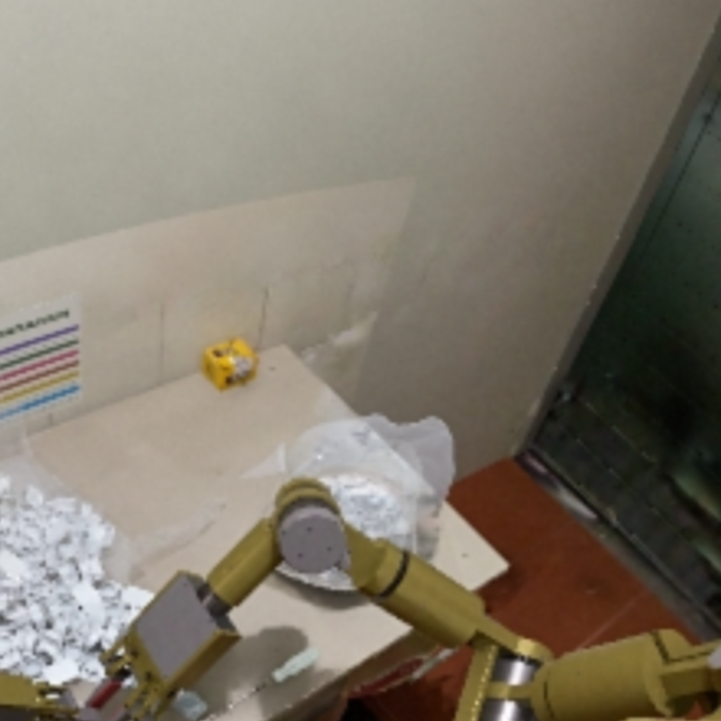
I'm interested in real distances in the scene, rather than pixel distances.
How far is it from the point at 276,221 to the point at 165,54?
0.390 meters

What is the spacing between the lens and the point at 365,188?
1.400m

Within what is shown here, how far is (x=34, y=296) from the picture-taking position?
1.071 m

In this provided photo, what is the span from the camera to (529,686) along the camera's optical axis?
0.744 m

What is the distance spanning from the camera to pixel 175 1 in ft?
3.085

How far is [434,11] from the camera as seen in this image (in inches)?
48.31

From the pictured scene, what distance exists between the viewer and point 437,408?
210.6 centimetres

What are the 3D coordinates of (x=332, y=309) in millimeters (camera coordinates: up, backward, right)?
(100, -1555, -54)

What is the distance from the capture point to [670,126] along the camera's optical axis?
1.920 metres

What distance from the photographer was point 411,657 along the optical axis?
4.450ft

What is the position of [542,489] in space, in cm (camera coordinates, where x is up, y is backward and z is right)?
(-42.2, -257.2, 60.5)

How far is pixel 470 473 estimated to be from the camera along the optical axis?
2548 millimetres

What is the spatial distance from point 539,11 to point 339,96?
17.85 inches

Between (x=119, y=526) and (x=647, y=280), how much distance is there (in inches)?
66.16

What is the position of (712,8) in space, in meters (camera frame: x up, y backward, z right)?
(0.907, -1.715, 0.830)
